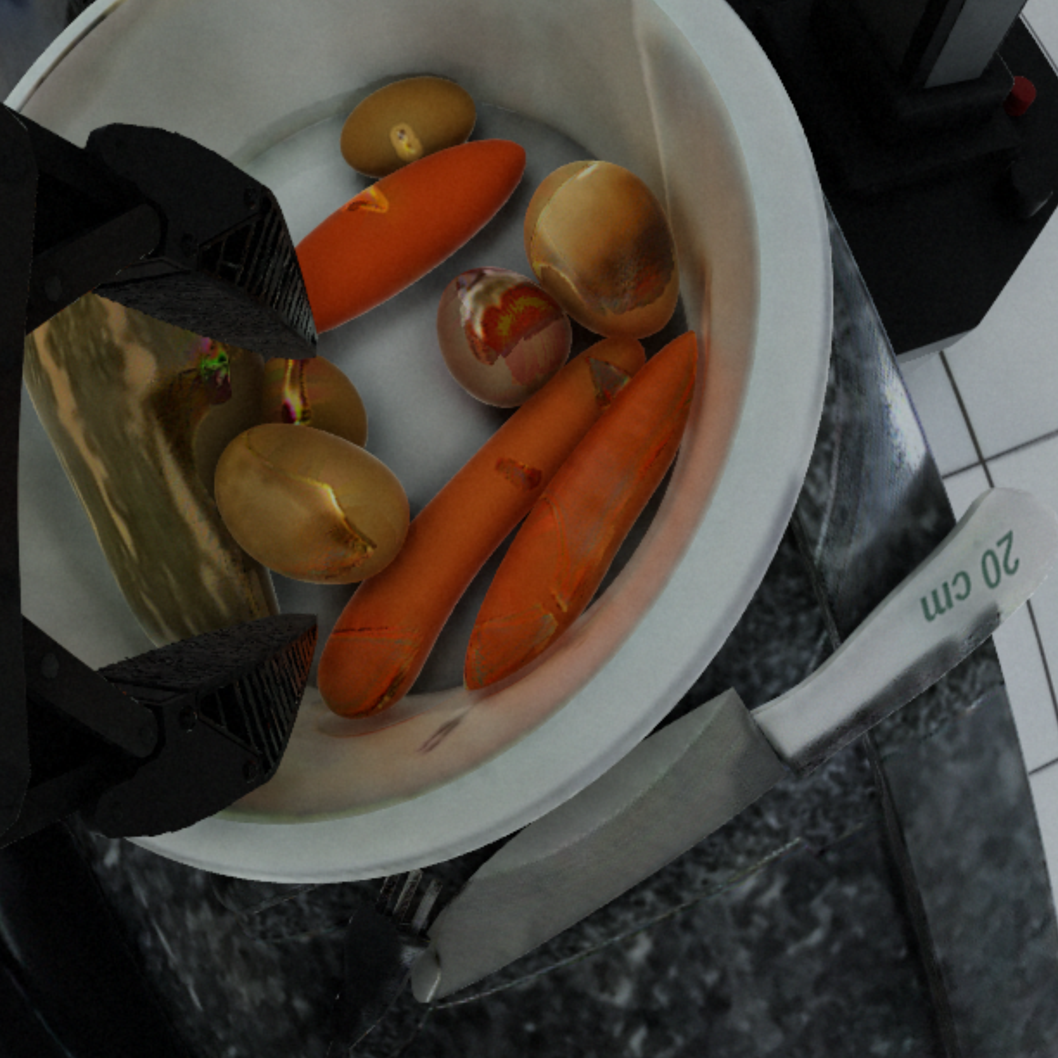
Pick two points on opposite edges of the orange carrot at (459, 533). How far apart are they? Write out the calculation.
Real size ≈ 12.8 cm
Opposite edges: (330, 712), (598, 342)
Size in the image = sqrt((598 - 330)^2 + (712 - 342)^2) = 457 px
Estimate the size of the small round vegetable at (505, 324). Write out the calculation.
Real size ≈ 3.5 cm
Opposite edges: (453, 378), (542, 288)
Size in the image = sqrt((542 - 453)^2 + (378 - 288)^2) = 127 px
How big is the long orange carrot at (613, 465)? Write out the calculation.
Real size ≈ 11.1 cm
Opposite edges: (482, 687), (693, 331)
Size in the image = sqrt((693 - 482)^2 + (687 - 331)^2) = 414 px
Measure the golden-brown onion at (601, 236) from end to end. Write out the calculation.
Real size ≈ 4.9 cm
Opposite edges: (601, 160), (601, 335)
Size in the image = 335 - 160 = 175 px
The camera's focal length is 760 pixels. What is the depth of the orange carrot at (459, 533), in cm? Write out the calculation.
Depth = focal length * real size / size in the image = 760 * 12.8 / 457 = 21.3 cm
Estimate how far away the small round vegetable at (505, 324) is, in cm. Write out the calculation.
Depth = focal length * real size / size in the image = 760 * 3.5 / 127 = 20.9 cm
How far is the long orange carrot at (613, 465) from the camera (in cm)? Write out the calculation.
Depth = focal length * real size / size in the image = 760 * 11.1 / 414 = 20.4 cm
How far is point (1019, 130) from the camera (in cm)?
71.6
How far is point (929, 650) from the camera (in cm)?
18.2
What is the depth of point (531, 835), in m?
0.210
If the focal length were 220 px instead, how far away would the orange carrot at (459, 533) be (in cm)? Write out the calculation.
Depth = focal length * real size / size in the image = 220 * 12.8 / 457 = 6.2 cm
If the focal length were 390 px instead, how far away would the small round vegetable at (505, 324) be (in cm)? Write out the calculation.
Depth = focal length * real size / size in the image = 390 * 3.5 / 127 = 10.7 cm
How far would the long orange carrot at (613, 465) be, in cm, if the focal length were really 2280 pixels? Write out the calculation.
Depth = focal length * real size / size in the image = 2280 * 11.1 / 414 = 61.1 cm
